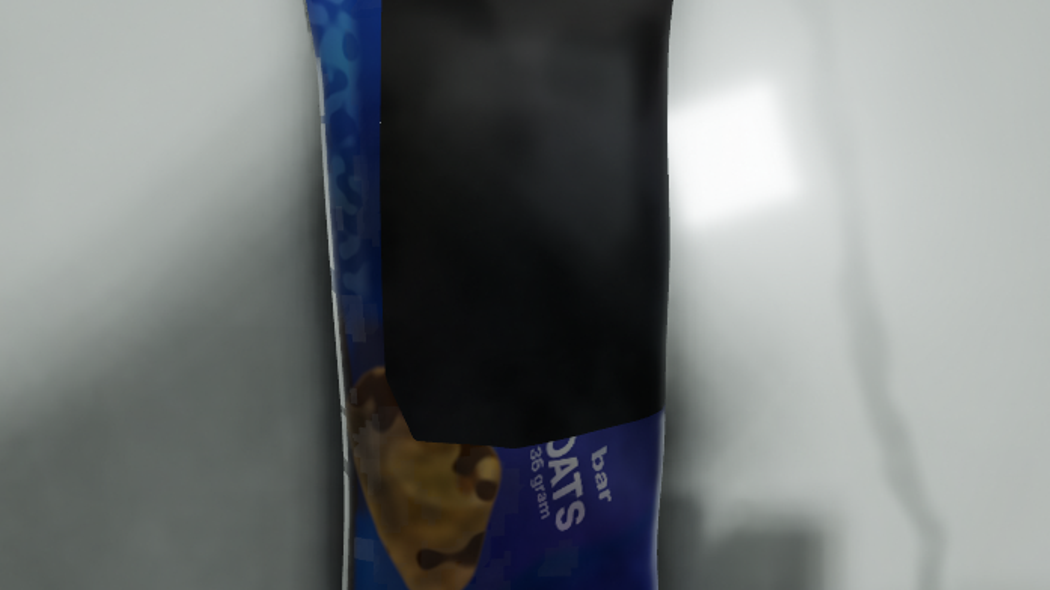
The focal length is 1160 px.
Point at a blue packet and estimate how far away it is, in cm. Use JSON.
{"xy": [458, 234], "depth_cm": 15.1}
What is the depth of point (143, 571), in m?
0.174
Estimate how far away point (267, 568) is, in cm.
17.4
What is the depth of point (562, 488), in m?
0.160
